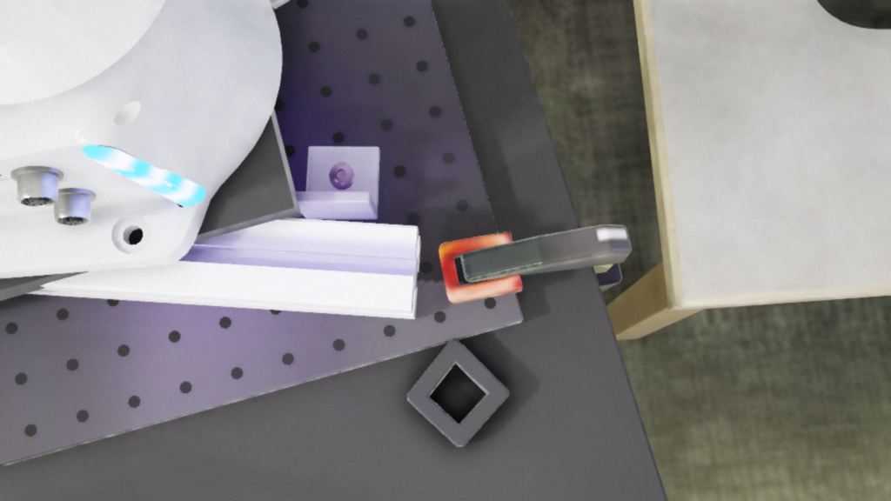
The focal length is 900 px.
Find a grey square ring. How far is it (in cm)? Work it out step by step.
Position in the image: (493, 400)
Opposite edges: (429, 367), (486, 420)
Apparent size = √((486 − 429)² + (420 − 367)²) = 78 px
Actual size ≈ 3.6 cm
Distance from the camera = focal length × actual size / apparent size = 900 × 3.6 / 78 = 41.5 cm
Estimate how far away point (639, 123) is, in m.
1.24
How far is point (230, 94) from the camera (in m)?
0.37
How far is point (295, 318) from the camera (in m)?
0.43
